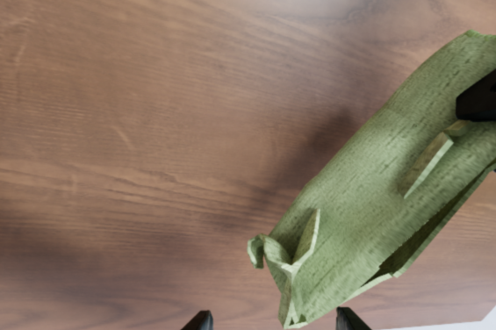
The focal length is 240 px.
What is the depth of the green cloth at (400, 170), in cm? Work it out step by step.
Real size ≈ 6.9 cm
Edges: (360, 128), (448, 221)
Size in the image = √((448 - 360)² + (221 - 128)²) = 128 px
Depth = focal length × real size / size in the image = 240 × 6.9 / 128 = 12.9 cm
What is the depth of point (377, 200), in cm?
12.9
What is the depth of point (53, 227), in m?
0.272
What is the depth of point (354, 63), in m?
0.255
